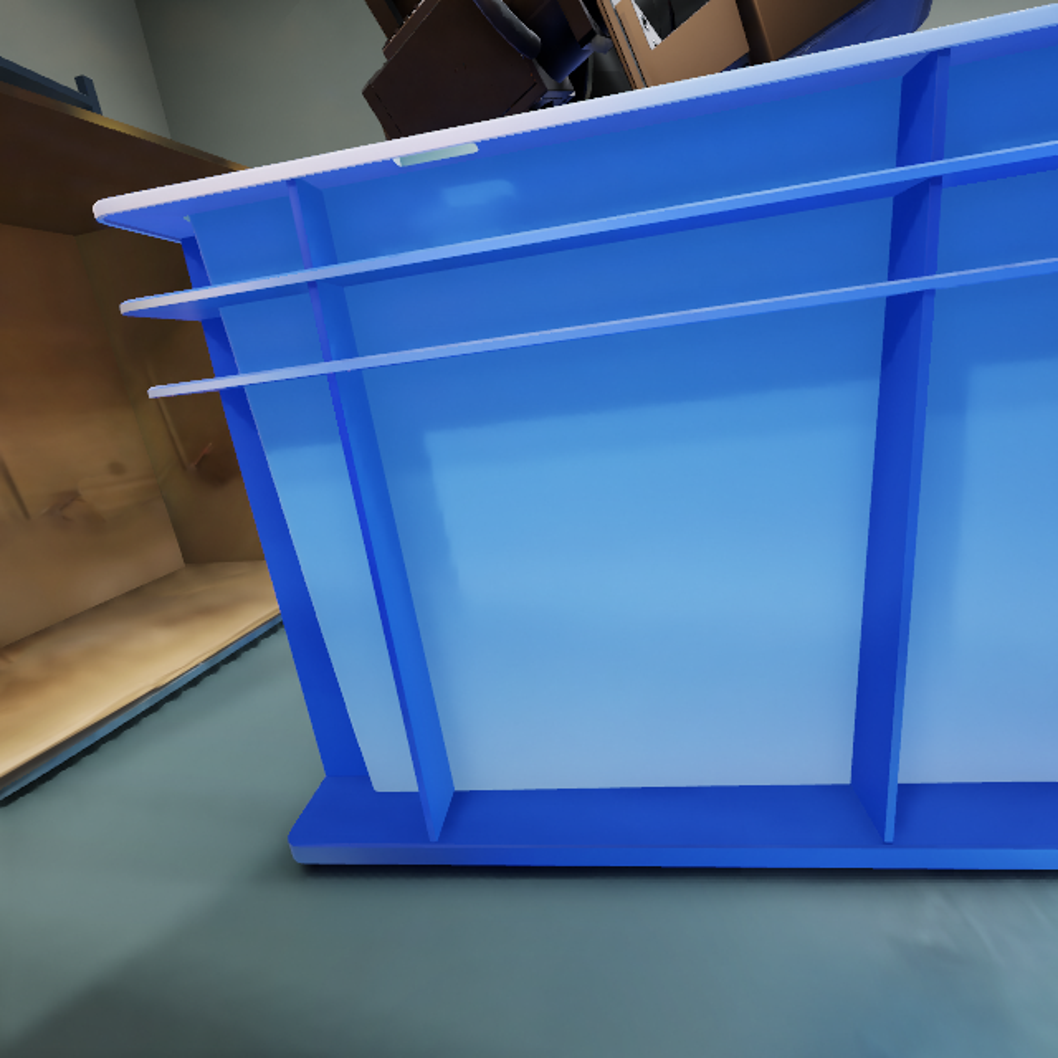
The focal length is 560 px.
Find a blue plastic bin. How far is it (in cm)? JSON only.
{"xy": [629, 519], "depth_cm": 16.9}
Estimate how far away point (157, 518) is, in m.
0.558
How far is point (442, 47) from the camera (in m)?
0.200
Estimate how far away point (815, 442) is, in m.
0.155
